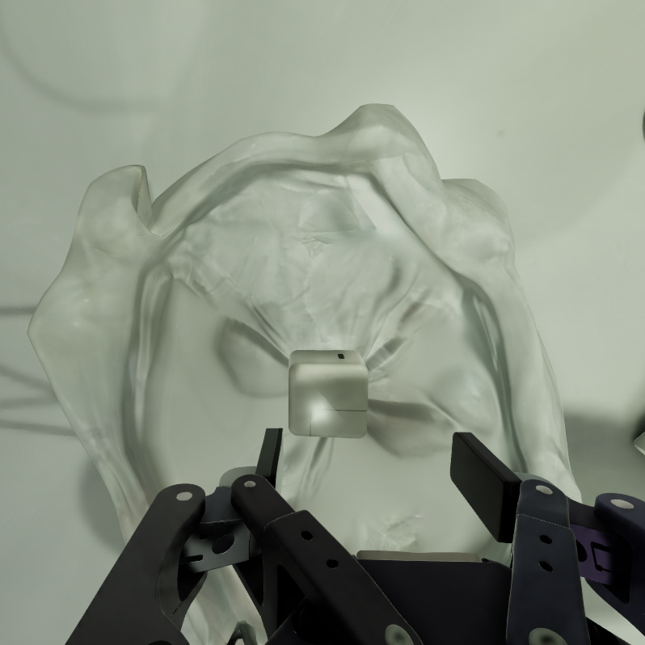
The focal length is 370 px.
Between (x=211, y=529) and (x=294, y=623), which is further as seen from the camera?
(x=211, y=529)

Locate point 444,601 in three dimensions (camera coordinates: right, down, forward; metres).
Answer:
(0.024, 0.059, 0.078)

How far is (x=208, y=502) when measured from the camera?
4.21 inches

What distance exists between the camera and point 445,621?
74 millimetres

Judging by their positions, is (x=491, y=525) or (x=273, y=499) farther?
(x=491, y=525)

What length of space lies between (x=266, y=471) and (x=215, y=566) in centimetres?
2.9

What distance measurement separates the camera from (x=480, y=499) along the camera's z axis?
0.446 feet

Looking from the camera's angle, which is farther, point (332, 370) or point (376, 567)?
point (332, 370)

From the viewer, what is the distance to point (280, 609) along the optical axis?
0.086 metres

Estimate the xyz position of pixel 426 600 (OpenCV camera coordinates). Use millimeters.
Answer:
(21, 59, 78)

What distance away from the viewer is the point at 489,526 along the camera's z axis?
5.13 inches

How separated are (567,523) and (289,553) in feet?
0.239

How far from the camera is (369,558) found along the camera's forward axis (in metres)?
0.089

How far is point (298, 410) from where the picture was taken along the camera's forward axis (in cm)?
20.2

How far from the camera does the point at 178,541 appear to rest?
3.43 inches

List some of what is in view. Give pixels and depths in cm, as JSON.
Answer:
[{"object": "small white block", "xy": [322, 383], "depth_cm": 20.0}]

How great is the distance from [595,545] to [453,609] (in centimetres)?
6.0

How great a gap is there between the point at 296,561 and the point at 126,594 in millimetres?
35
